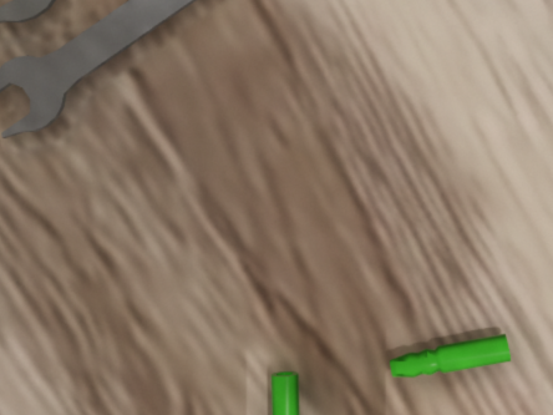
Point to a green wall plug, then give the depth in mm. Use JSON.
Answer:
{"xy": [284, 380], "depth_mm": 209}

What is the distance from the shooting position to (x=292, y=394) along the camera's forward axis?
20.9cm

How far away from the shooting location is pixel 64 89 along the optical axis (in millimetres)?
221

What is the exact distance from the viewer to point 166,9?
0.713 ft

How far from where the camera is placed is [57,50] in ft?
0.728
